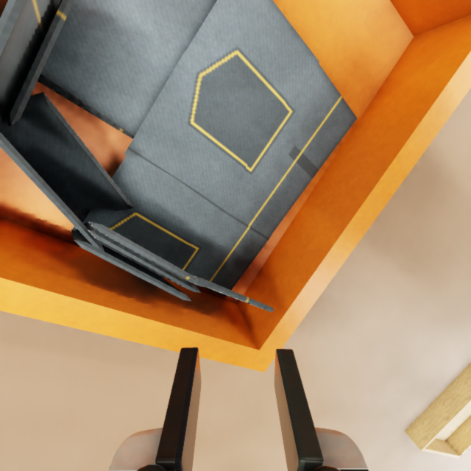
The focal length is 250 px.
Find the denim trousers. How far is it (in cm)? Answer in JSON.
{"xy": [220, 144], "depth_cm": 20.2}
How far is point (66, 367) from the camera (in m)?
0.26
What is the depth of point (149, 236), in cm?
21.2
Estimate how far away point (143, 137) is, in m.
0.18
